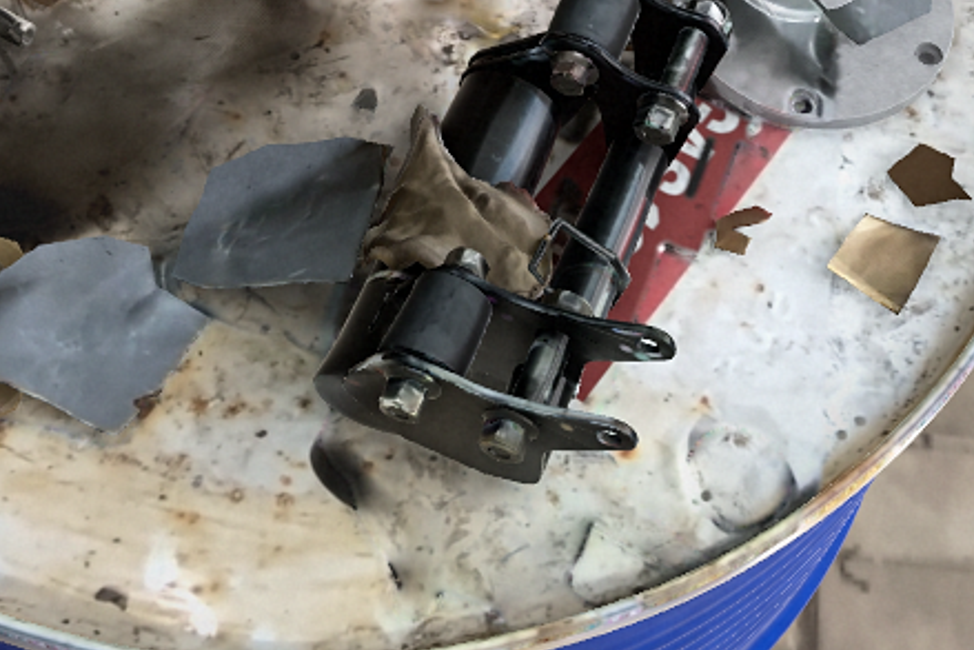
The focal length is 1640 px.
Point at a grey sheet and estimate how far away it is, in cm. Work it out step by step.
Position in the image: (112, 342)
Endpoints: (4, 270), (166, 380)
Span in pixels = sqrt((166 - 4)^2 + (380 - 270)^2) = 196 px
True span ≈ 6.8 cm
Depth = focal length * true span / span in pixels = 1640 * 6.8 / 196 = 56.9 cm
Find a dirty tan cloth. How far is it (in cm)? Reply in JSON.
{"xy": [429, 196], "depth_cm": 56.8}
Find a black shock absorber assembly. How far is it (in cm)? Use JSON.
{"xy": [529, 344], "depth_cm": 54.8}
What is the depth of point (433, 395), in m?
0.52
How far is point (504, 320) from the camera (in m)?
0.54
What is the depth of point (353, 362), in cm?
53.9
